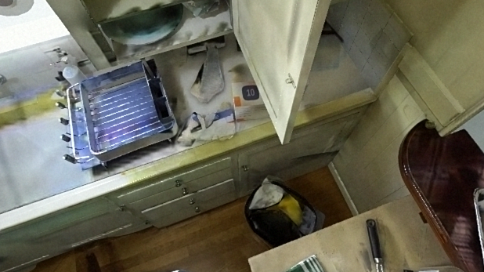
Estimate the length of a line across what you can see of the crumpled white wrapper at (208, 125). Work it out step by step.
Physical size ≈ 22.0 cm
Edge pixels: (178, 136), (233, 117)
Apparent size = sqrt((233 - 178)^2 + (136 - 117)^2) = 58 px
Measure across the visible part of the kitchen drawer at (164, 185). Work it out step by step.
Physical size ≈ 46.2 cm
Edge pixels: (123, 200), (231, 162)
Apparent size = sqrt((231 - 123)^2 + (200 - 162)^2) = 114 px
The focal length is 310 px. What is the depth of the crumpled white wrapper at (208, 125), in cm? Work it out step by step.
Depth = focal length * physical size / apparent size = 310 * 22.0 / 58 = 117.6 cm
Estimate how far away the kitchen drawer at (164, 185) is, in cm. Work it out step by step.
Depth = focal length * physical size / apparent size = 310 * 46.2 / 114 = 125.6 cm
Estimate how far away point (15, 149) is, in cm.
119.2
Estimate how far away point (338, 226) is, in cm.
103.3
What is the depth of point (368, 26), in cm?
118.9
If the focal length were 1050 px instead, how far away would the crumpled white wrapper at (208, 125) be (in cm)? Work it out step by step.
Depth = focal length * physical size / apparent size = 1050 * 22.0 / 58 = 398.3 cm
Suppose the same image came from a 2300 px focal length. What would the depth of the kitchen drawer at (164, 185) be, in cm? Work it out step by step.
Depth = focal length * physical size / apparent size = 2300 * 46.2 / 114 = 932.1 cm
